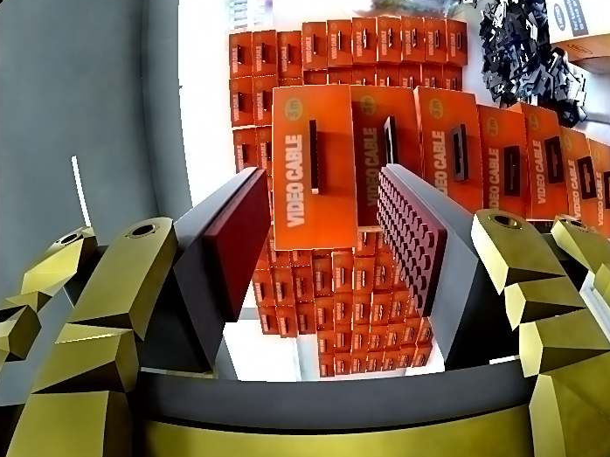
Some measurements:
What's the distance from my viewpoint to the orange box at <324, 123> (centimetres)? -> 15.1
distance from fingertips to the point at <516, 78> (centimetres)? -> 39.1
Tell me how far the end effector's fingertips are from the point at <597, 201>. Give it in centimetres. -> 27.7
Where do I need to move, side to side and up and down, to be pointing at the orange box at <324, 123> (centimetres)? Count right and down as positive. -> +0.2, -2.2
sideways offset the point at <463, 162> vs gripper
Give it in centimetres. Positive means right. -> +8.9
How far forward, along the gripper's axis, is the point at <463, 162> from the tips of the jaws (centimetres)? -> 6.9
